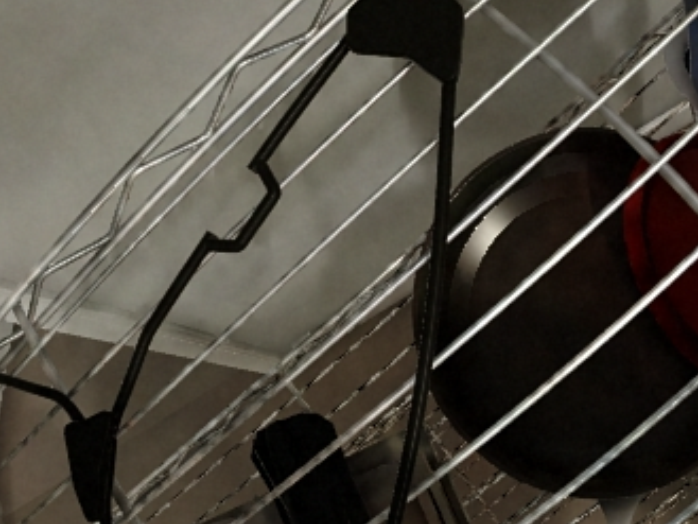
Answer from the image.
Prompt: How far back from the lens is the black clothes hanger at (425, 22) (centimeters)?
Response: 25.9 cm.

Prompt: How far back from the lens is the surface at (136, 315) (centimeters)?
Response: 88.7 cm.

Prompt: How far back from the lens is the surface at (147, 5) (centimeters)?
Response: 49.0 cm.

Prompt: How far back from the lens is the surface at (219, 245) (centimeters)?
Response: 27.2 cm.

Prompt: How far back from the lens is the surface at (692, 293) (centimeters)?
Response: 45.4 cm.

Prompt: How far back from the lens is the surface at (189, 300) (centimeters)?
Response: 93.2 cm.

Prompt: Estimate depth: the surface at (310, 278). Answer in centimeters.
Response: 106.0 cm.

Prompt: Give the depth of the surface at (622, 408) relative to the camera. Answer in centimeters.
Response: 48.4 cm.

